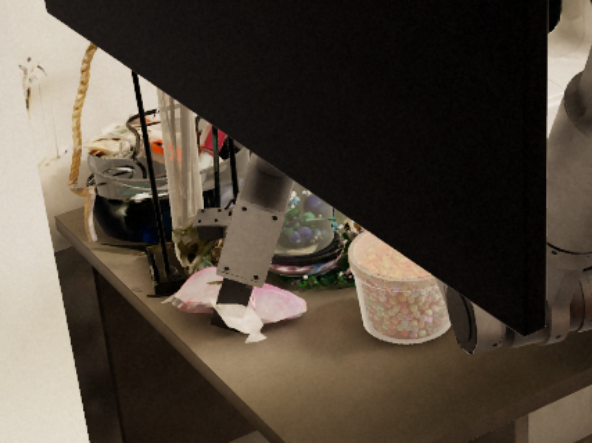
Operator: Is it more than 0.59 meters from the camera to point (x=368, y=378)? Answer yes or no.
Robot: yes
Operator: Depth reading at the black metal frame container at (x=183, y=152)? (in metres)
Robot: 1.37 meters
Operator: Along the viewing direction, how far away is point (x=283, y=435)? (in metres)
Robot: 1.19 meters
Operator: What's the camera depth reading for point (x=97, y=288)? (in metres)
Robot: 1.58 meters
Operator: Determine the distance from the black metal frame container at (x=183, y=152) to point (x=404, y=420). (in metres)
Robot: 0.35 meters
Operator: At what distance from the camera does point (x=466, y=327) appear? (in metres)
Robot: 1.02 meters
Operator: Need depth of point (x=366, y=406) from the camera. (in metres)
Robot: 1.22 meters
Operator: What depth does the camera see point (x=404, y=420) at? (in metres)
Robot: 1.19 meters
